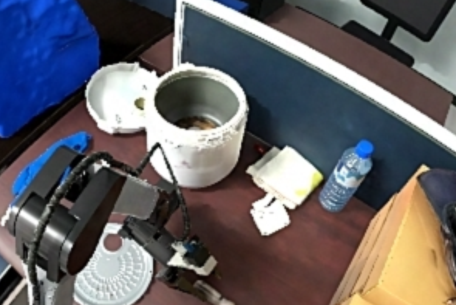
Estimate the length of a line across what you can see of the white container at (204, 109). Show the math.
Real span ~ 19.7 cm
Edge pixels: (145, 116), (242, 137)
Span in the image = sqrt((242 - 145)**2 + (137 - 116)**2) = 99 px
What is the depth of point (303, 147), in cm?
91.0
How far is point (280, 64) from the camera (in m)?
0.764
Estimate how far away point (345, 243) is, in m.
0.869
